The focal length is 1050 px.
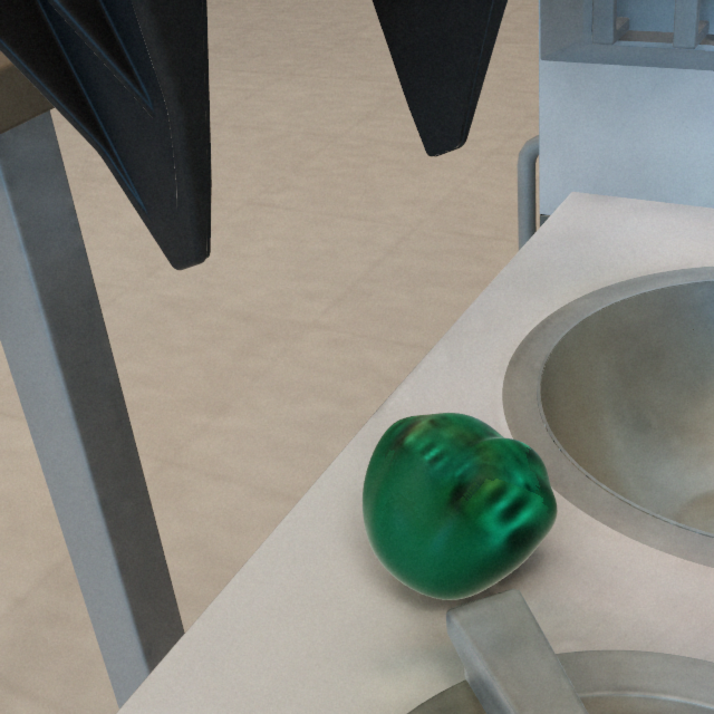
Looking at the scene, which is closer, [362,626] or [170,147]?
[170,147]

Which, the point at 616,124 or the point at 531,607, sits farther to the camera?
the point at 616,124

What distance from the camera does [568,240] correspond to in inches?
16.41

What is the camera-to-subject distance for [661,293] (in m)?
0.38

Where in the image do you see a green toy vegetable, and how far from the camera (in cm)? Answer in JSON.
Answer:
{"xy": [449, 475], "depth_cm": 24.2}

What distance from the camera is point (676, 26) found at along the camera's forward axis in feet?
1.22

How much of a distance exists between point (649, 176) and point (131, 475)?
25.4cm

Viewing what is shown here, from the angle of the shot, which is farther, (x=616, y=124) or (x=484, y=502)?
(x=616, y=124)

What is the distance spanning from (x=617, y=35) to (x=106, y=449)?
261mm

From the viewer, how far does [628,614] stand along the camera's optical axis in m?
0.25

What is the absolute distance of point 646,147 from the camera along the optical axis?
42.9 centimetres

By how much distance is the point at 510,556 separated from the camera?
0.24 m

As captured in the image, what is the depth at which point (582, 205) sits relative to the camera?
1.451 ft

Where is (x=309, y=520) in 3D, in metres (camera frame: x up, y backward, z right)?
(-0.045, -0.289, -0.013)

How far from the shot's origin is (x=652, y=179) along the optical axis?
0.43m

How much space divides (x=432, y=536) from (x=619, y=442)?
154 millimetres

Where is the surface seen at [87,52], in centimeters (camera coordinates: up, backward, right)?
(5.8, -20.0, -5.1)

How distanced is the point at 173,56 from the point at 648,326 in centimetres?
24.9
